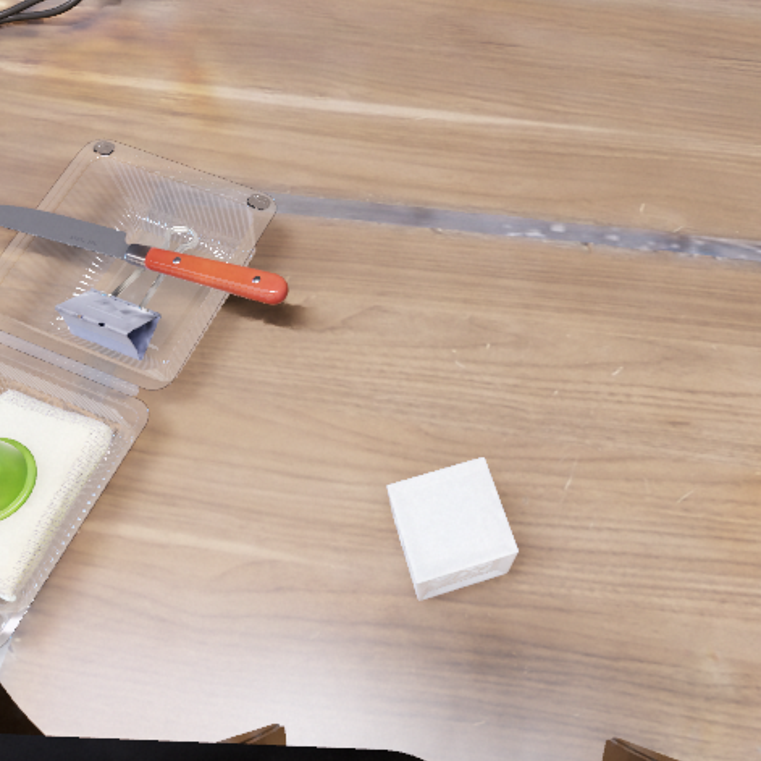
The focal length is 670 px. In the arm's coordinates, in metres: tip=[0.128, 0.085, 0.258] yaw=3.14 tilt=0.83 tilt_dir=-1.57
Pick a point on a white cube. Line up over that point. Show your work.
White cube: pixel (464, 517)
Spot straight below the gripper: (438, 728)
Gap right in the image ≈ 0.009 m
Gap up in the image ≈ 0.098 m
Image right, in the arm's axes = (cos(yaw), sin(yaw)) = (cos(3.14), sin(3.14)) = (-1.000, 0.002)
Image up, in the arm's axes = (-sin(yaw), cos(yaw)) = (-0.002, -1.000)
Move = gap right · image right + gap up · image up = 0.009 · (-1.000, 0.002) + 0.098 · (-0.002, -1.000) = (-0.009, -0.098) m
New position = tip + move = (0.128, 0.085) + (-0.009, -0.098) = (0.119, -0.013) m
Length of the move = √((-0.009)² + (-0.098)²) = 0.098 m
Lined up before the move (within 0.02 m)? 0.098 ≥ 0.02, so no
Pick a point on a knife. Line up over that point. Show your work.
Knife: pixel (239, 278)
Spot straight below the gripper: (438, 728)
Gap right in the image ≈ -0.122 m
Gap up in the image ≈ 0.234 m
Image right, in the arm's axes = (cos(yaw), sin(yaw)) = (cos(3.14), sin(3.14)) = (-1.000, 0.002)
Image up, in the arm's axes = (-sin(yaw), cos(yaw)) = (-0.002, -1.000)
Move = gap right · image right + gap up · image up = -0.122 · (-1.000, 0.002) + 0.234 · (-0.002, -1.000) = (0.122, -0.234) m
New position = tip + move = (0.128, 0.085) + (0.122, -0.234) = (0.250, -0.149) m
Length of the move = √(0.122² + (-0.234)²) = 0.264 m
Lined up before the move (within 0.02 m)? 0.264 ≥ 0.02, so no
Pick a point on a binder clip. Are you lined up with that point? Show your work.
Binder clip: pixel (136, 332)
Spot straight below the gripper: (438, 728)
Gap right in the image ≈ -0.198 m
Gap up in the image ≈ 0.224 m
Image right, in the arm's axes = (cos(yaw), sin(yaw)) = (cos(3.14), sin(3.14)) = (-1.000, 0.002)
Image up, in the arm's axes = (-sin(yaw), cos(yaw)) = (-0.002, -1.000)
Move = gap right · image right + gap up · image up = -0.198 · (-1.000, 0.002) + 0.224 · (-0.002, -1.000) = (0.198, -0.224) m
New position = tip + move = (0.128, 0.085) + (0.198, -0.224) = (0.326, -0.139) m
Length of the move = √(0.198² + (-0.224)²) = 0.299 m
Lined up (within 0.02 m)? 0.299 ≥ 0.02, so no
